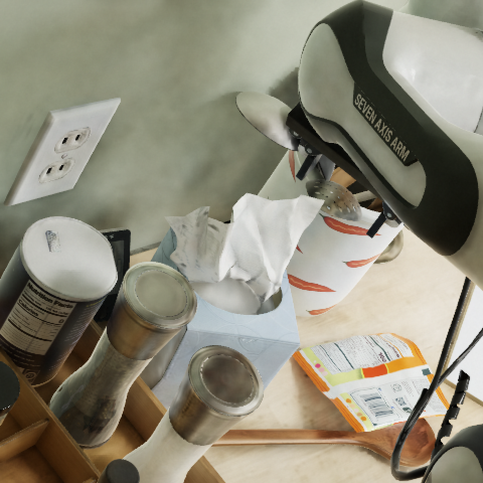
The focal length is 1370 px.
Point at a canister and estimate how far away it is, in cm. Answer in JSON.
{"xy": [45, 285], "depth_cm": 110.5}
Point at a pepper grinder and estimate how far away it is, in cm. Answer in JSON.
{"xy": [82, 396], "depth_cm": 116.2}
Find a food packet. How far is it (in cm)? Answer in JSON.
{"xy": [371, 367], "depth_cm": 139.3}
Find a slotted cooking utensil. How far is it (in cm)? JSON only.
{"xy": [342, 203], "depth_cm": 121.9}
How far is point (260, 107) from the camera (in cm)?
122.5
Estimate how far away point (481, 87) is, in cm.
92.4
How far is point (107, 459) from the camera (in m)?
1.200
